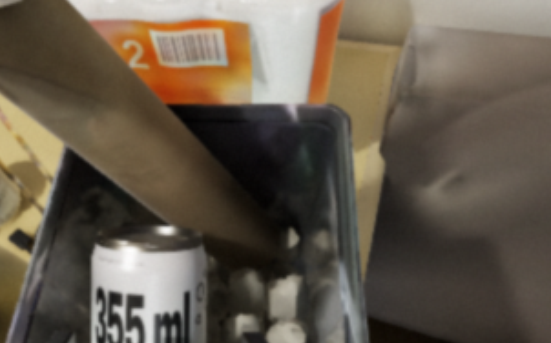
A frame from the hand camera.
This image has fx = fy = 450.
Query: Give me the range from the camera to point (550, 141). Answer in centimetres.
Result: Point (550, 141) sits about 61.1 centimetres away.
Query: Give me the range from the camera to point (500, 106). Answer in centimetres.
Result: Point (500, 106) sits about 60.7 centimetres away.
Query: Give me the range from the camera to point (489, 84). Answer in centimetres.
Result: Point (489, 84) sits about 61.9 centimetres away.
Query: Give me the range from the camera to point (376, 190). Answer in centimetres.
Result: Point (376, 190) sits about 63.2 centimetres away.
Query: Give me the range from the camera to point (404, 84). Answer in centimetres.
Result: Point (404, 84) sits about 62.1 centimetres away.
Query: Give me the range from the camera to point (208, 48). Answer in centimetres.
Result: Point (208, 48) sits about 42.2 centimetres away.
